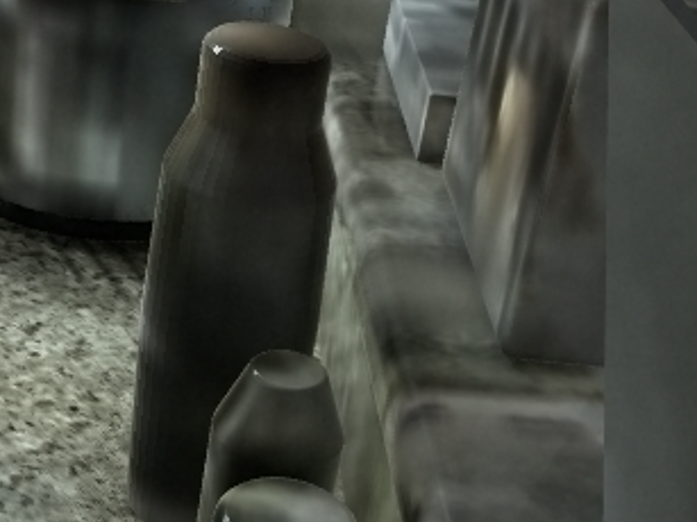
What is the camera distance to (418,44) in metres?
0.85

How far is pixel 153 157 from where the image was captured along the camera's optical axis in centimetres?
89.8

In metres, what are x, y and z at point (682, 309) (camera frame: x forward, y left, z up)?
(0.378, -0.083, -0.012)

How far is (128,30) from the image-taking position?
0.86 metres

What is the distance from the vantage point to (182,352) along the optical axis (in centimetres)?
62.7

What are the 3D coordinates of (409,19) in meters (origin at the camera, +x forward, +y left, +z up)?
(0.888, -0.035, 0.142)

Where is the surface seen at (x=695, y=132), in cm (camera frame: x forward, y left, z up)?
(35.4, -8.0, 2.9)

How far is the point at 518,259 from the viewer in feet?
2.01

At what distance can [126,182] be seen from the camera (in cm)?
90.0

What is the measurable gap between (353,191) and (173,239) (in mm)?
171

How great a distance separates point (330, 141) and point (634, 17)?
44.5cm

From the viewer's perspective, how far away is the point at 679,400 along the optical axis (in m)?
0.39

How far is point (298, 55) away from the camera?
59.1cm

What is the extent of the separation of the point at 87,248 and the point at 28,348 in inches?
5.04

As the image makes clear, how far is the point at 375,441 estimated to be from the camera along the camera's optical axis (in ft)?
2.18
